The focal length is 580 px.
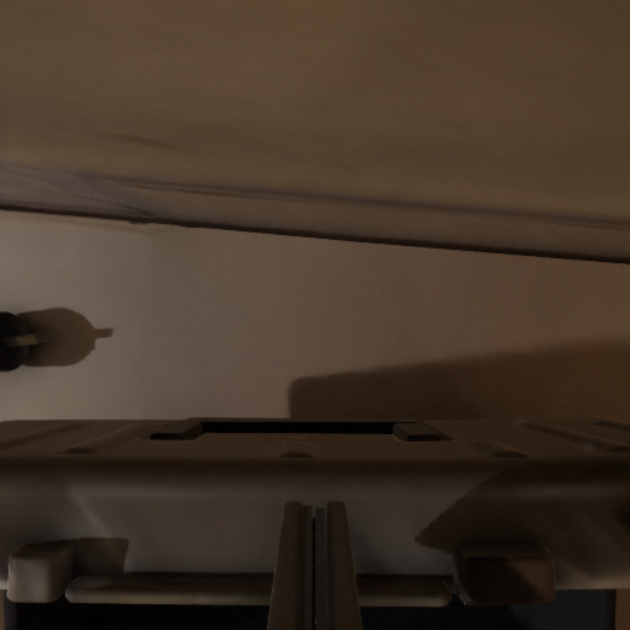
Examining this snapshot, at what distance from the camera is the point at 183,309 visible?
38.9 centimetres

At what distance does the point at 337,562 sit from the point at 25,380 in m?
0.346

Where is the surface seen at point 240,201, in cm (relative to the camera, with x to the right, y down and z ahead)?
(-3.9, -5.9, 30.0)

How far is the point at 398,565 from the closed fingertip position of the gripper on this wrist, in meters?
0.036

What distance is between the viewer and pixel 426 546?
15.6 cm

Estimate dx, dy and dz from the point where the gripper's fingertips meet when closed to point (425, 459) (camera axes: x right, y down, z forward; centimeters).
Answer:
(3.3, -0.8, 4.2)

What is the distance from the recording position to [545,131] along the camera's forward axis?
0.463ft

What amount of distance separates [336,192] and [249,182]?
0.125 ft

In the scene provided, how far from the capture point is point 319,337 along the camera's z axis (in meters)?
0.391

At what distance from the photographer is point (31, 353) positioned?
1.282 ft

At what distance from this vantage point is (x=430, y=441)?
215mm

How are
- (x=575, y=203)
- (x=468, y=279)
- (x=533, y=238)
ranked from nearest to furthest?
(x=575, y=203)
(x=533, y=238)
(x=468, y=279)

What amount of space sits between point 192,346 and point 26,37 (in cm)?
29.1

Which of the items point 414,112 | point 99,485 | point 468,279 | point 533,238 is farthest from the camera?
point 468,279

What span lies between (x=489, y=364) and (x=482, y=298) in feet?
0.150

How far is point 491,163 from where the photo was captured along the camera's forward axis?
6.98 inches

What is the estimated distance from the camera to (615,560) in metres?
0.155

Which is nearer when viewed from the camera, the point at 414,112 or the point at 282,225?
the point at 414,112

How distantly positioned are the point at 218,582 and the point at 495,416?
0.287 meters

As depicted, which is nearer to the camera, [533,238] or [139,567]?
[139,567]

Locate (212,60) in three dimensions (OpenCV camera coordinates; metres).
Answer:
(-0.020, -0.051, 0.114)

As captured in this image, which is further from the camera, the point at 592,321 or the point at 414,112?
the point at 592,321

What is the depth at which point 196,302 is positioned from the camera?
0.389 meters

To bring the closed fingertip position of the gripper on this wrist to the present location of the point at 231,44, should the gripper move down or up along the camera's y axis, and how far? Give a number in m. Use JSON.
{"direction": "up", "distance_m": 0.101}

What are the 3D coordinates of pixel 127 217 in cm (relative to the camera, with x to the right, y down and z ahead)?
(-13.8, -7.2, 42.5)

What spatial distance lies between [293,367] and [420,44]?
30.6 cm

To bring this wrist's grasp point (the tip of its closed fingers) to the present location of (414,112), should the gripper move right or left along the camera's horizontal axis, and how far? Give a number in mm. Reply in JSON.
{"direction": "right", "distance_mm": 23}
